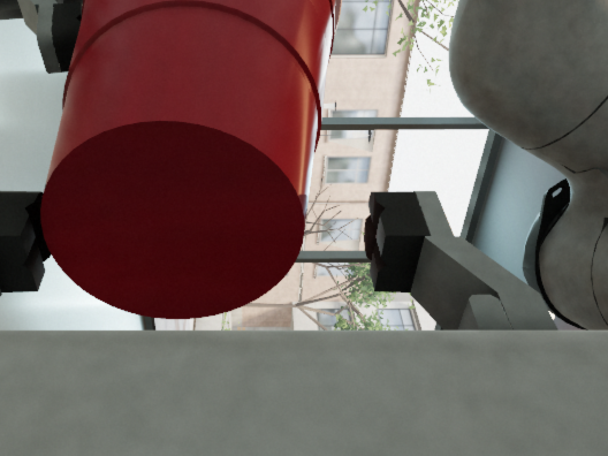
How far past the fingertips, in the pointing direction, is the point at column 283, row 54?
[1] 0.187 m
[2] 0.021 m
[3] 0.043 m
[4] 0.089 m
2

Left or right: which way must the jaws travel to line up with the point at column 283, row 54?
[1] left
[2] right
2

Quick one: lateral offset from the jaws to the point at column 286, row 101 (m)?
Right by 0.018 m

